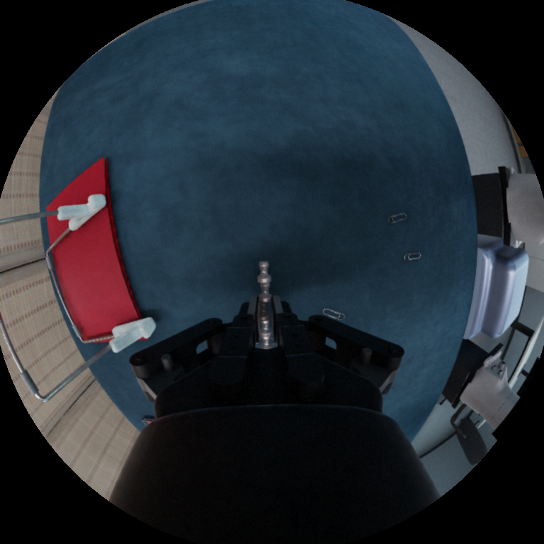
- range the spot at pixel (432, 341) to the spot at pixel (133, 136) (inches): 19.8
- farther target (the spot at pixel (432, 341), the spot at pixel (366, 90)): spot at pixel (432, 341)
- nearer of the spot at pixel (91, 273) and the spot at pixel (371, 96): spot at pixel (371, 96)
